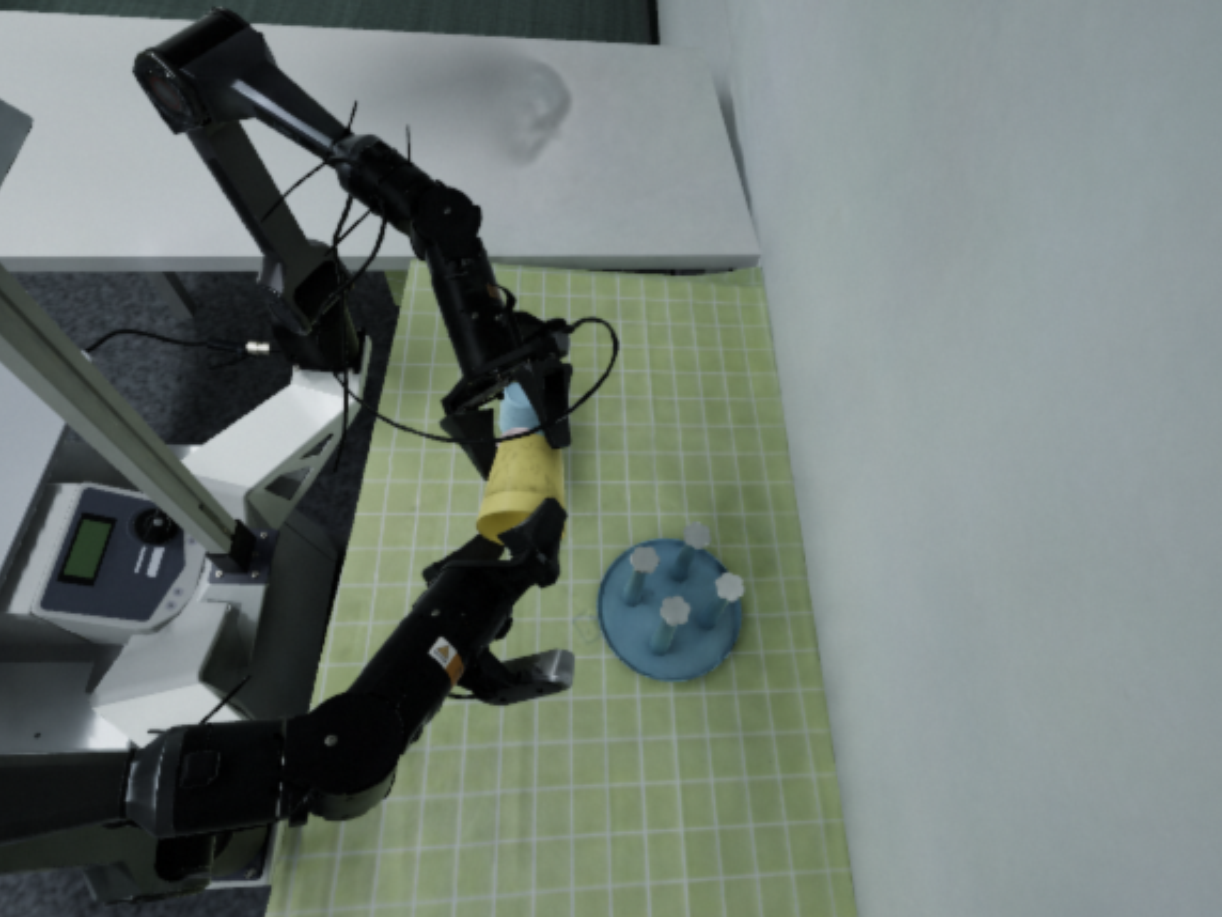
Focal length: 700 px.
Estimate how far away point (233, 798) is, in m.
0.374
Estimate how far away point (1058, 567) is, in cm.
47.1
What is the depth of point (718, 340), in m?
1.108
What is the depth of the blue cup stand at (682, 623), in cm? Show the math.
Physical size ≈ 18.3 cm
Edge pixels: (631, 547), (712, 668)
Size in the image = sqrt((712 - 631)^2 + (668 - 547)^2) = 146 px
Depth = focal length * physical size / size in the image = 700 * 18.3 / 146 = 87.7 cm
